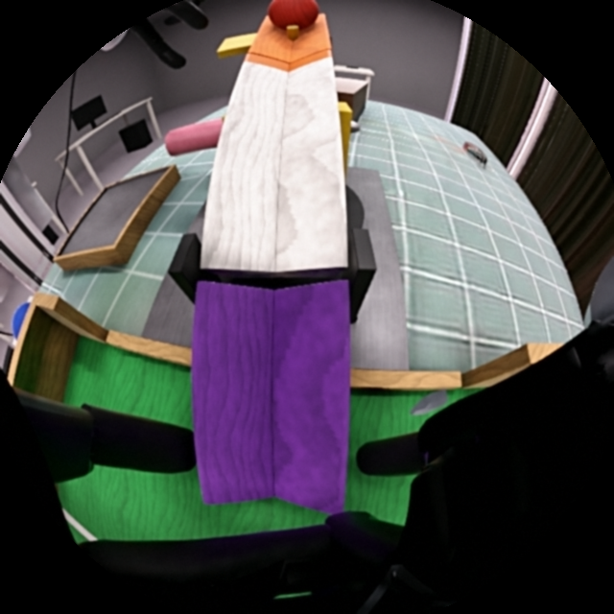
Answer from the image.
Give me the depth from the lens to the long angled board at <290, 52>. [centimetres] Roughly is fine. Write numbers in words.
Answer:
nine centimetres
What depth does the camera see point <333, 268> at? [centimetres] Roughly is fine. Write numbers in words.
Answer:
eight centimetres
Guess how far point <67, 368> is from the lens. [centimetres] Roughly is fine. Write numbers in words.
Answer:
nine centimetres
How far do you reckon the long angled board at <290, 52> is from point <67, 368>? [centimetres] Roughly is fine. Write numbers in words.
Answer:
twenty-eight centimetres
